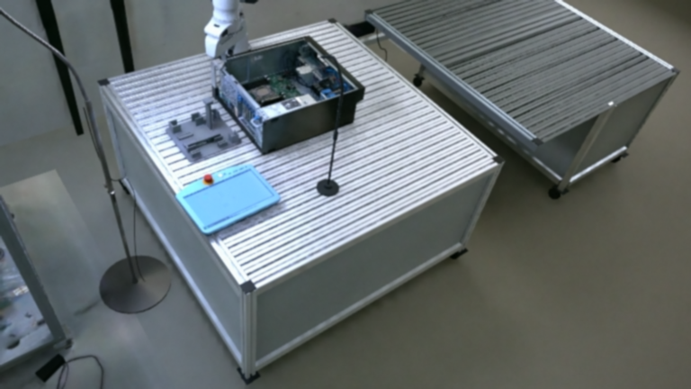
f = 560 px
- I'd like the distance from the camera to the teach pendant at x=225, y=194. Measure in m.
- Close to 1.90 meters.
- Is the grey parts holder tray at x=197, y=131 or point x=577, y=274 the nearer one?
- The grey parts holder tray at x=197, y=131 is closer to the camera.
- Is the distance from the camera to point x=596, y=92 smaller than the distance from the camera to point x=238, y=104? Yes or no?
- No.
- Which of these is closer to the viewer: point x=478, y=271 or the open computer case at x=237, y=87?
- The open computer case at x=237, y=87 sits closer.
- From where this photo was taken, how far away is point x=400, y=203, in m?
- Around 2.03 meters.
- Depth estimate for point x=70, y=277, please. Measure in m.
- 2.42 meters.
